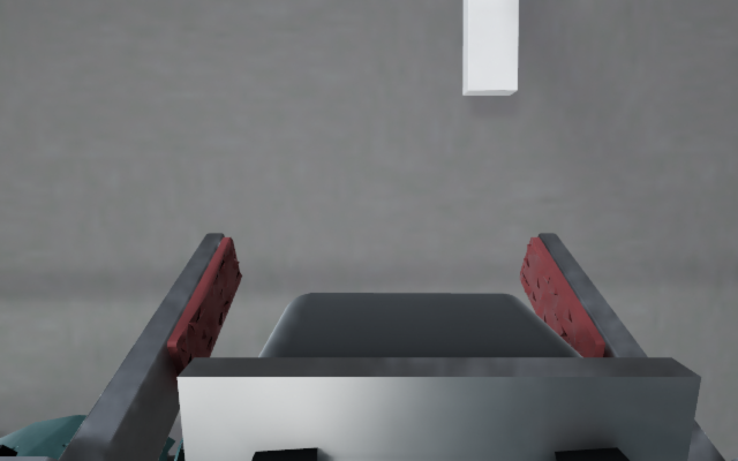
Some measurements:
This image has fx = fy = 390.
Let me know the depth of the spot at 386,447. 2.1 cm
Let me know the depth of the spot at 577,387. 2.0 cm
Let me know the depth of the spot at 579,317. 8.8 cm
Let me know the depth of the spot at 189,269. 10.1 cm
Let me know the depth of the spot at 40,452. 50.9 cm
